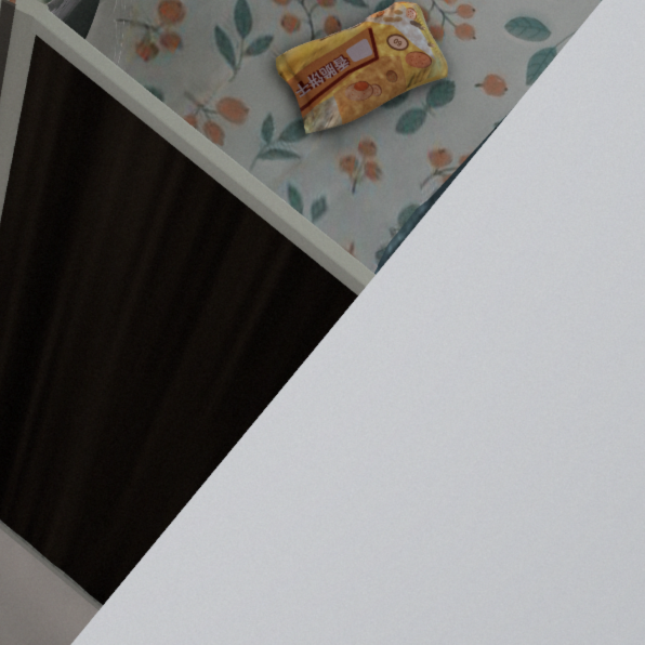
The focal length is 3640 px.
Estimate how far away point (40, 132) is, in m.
2.81
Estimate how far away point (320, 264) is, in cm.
258.2
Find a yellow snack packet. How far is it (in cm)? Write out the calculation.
Position in the image: (352, 67)
Opposite edges: (295, 96), (431, 34)
Apparent size = sqrt((431 - 295)**2 + (96 - 34)**2) = 149 px
Physical size ~ 15.3 cm
Depth = focal length * physical size / apparent size = 3640 * 15.3 / 149 = 373.8 cm
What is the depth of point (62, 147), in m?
2.81
